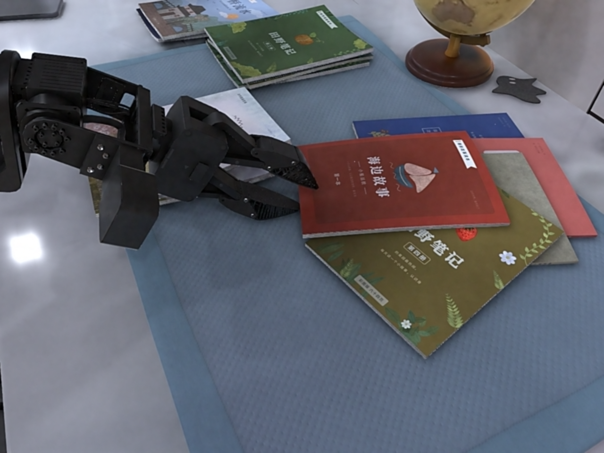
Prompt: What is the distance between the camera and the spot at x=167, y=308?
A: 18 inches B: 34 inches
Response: A: 18 inches

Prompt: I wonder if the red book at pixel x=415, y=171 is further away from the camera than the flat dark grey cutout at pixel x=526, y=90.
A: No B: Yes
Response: A: No

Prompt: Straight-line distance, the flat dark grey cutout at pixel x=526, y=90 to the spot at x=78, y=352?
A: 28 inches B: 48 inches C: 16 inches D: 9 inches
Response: A: 28 inches

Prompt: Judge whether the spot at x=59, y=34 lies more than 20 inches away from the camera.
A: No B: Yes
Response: B: Yes

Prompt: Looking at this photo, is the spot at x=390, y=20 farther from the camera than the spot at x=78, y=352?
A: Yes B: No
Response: A: Yes

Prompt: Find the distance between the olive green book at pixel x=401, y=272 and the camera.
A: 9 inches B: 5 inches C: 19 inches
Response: C: 19 inches

